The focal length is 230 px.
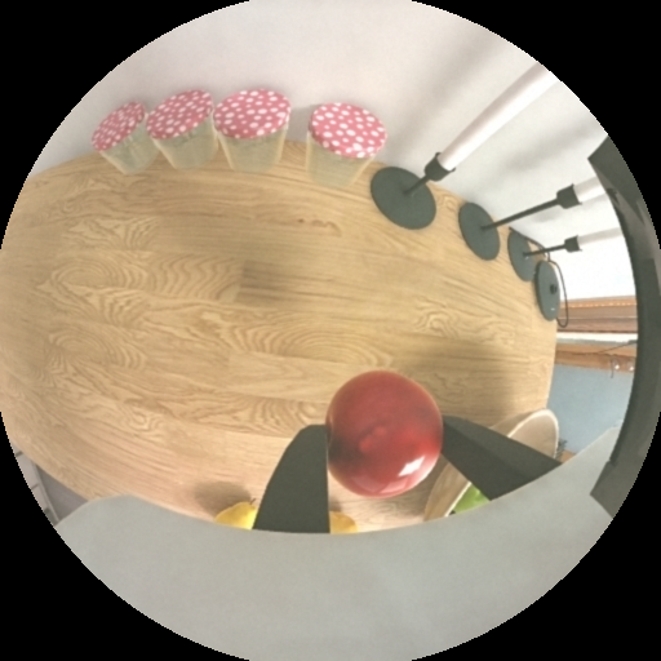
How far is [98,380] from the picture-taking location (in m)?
0.206

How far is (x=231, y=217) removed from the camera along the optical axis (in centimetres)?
24.7

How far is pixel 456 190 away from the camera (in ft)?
1.017

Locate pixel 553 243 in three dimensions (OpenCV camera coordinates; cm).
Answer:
(50.3, -19.7, 33.2)

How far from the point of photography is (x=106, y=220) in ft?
0.665

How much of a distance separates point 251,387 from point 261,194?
23.9 centimetres

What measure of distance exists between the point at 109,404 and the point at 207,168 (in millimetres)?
354

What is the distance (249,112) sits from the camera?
159 mm

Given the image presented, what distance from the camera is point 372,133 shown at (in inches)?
7.36

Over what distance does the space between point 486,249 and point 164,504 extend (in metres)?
0.664

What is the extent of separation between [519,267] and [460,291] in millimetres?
191

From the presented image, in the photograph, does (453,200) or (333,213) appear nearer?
(333,213)

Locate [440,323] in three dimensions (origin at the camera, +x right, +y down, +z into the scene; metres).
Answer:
(0.157, -0.010, 0.308)

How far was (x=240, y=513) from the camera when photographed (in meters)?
0.217

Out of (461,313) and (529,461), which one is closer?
(529,461)

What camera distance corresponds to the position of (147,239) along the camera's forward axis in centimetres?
22.3
